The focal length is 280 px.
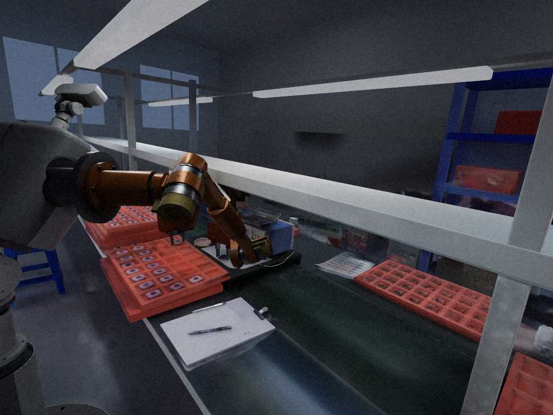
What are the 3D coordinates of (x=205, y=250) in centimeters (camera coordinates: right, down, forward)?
(-34.7, 21.0, 138.3)

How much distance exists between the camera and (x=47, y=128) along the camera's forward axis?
64.6cm

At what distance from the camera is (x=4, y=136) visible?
0.657 metres

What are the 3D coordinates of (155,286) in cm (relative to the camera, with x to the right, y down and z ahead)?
(-44.5, 28.9, 104.0)

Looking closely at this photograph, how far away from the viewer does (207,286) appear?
42.06 inches

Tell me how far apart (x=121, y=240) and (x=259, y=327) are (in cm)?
90.9

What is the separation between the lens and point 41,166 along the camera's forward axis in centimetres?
61.8

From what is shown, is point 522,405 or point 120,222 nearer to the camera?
point 522,405

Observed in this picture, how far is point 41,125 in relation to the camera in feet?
2.142

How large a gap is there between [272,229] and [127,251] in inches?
26.16

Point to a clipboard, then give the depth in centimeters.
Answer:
(195, 351), 80.7 centimeters

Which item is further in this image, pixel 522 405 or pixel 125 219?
pixel 125 219

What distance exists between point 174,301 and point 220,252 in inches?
15.32

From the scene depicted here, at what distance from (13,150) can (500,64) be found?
1.394 m

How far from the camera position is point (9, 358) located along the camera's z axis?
679mm

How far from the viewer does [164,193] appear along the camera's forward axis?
0.605 metres

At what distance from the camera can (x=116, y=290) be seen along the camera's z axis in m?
1.031

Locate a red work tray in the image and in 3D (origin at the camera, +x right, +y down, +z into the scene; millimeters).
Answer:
[183,259], at (-401, 226, 1219)
